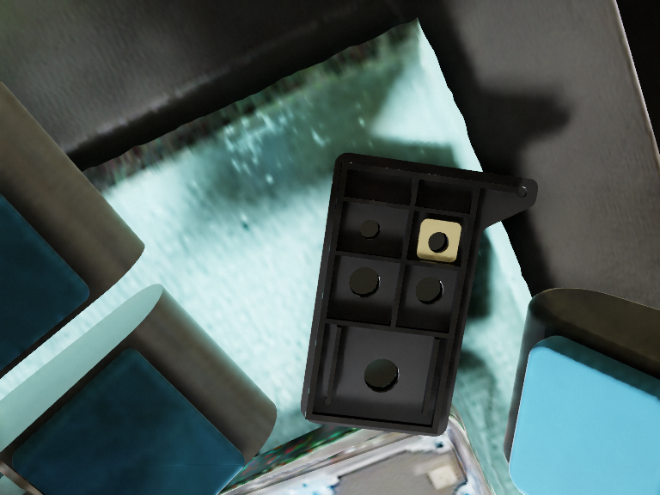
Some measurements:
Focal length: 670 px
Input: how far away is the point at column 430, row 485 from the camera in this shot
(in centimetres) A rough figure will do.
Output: Approximately 12 centimetres
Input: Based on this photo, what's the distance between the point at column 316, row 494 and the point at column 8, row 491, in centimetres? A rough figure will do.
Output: Approximately 5 centimetres
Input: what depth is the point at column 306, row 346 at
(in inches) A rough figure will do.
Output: Approximately 5 inches
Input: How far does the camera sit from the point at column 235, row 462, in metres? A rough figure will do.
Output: Approximately 0.09 metres
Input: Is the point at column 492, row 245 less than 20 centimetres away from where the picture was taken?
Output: Yes
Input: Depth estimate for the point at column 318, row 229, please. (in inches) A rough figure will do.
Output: Approximately 4 inches
